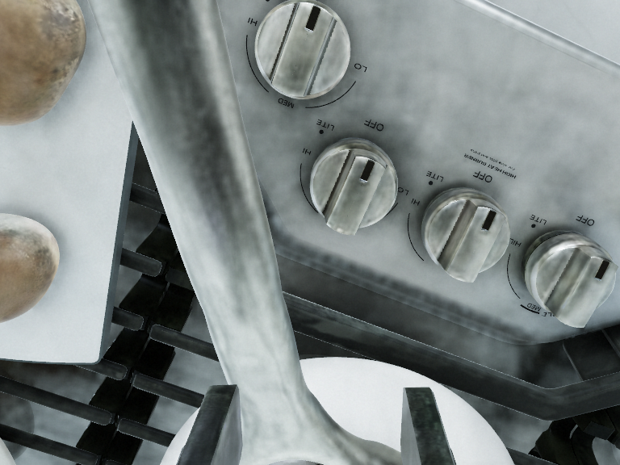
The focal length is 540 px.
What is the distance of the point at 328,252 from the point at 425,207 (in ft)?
0.19

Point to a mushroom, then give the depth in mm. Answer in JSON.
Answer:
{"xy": [4, 272], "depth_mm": 225}

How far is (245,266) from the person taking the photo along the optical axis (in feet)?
0.47

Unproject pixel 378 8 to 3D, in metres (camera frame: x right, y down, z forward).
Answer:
(0.032, -0.106, 0.257)

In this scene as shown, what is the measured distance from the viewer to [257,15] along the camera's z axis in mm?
259

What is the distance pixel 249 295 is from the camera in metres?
0.15

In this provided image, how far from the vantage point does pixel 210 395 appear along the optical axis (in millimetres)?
132

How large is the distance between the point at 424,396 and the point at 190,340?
188 millimetres

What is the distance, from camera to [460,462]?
0.22m

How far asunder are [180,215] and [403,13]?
175mm

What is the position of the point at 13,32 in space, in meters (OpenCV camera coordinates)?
(-0.098, -0.066, 0.184)

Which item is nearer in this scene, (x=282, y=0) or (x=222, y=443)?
(x=222, y=443)

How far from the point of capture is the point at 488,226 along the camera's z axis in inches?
9.82

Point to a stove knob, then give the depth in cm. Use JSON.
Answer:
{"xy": [458, 214], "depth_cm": 26.3}

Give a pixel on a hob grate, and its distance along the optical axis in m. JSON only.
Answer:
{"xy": [609, 373], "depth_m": 0.300}

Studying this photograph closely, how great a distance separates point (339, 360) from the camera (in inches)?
10.36

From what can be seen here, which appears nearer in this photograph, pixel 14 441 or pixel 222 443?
pixel 222 443

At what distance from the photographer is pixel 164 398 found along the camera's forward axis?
38.9 cm

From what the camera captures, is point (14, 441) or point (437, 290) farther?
point (14, 441)

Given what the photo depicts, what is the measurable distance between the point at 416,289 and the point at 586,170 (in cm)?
10.9
